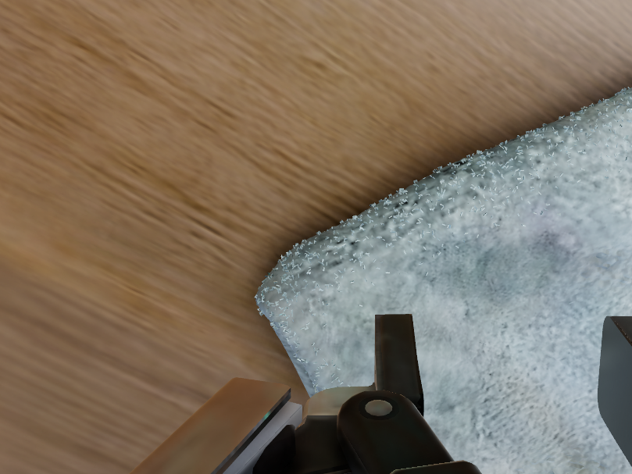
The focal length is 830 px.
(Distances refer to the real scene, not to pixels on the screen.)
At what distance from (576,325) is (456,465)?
6.92 inches

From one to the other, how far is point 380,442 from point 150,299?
16.7 cm

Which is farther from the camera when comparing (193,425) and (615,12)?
(615,12)

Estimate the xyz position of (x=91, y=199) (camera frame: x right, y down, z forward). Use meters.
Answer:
(-0.069, -0.011, 0.259)

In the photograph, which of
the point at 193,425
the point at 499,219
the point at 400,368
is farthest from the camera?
the point at 499,219

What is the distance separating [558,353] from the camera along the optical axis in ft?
0.88

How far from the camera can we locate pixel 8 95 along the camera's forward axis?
248 millimetres

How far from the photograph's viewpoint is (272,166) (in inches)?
10.33

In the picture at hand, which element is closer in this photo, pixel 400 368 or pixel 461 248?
pixel 400 368

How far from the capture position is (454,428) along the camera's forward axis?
27.3 cm

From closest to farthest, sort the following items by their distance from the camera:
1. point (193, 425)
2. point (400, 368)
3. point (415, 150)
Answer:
1. point (193, 425)
2. point (400, 368)
3. point (415, 150)

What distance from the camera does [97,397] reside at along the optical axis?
276mm

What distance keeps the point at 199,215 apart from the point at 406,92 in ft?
0.25

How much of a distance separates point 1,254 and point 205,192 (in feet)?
0.21

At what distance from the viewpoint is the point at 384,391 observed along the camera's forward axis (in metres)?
0.13

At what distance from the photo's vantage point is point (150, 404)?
10.96 inches

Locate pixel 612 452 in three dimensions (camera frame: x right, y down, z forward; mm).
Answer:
(101, 73, 280)

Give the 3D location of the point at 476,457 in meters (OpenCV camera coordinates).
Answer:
(0.054, 0.074, 0.277)

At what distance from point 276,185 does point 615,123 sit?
0.342 feet

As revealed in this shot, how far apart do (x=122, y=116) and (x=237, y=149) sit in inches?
1.40

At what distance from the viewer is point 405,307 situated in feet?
0.82

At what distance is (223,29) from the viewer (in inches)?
9.85

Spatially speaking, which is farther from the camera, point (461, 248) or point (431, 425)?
point (431, 425)
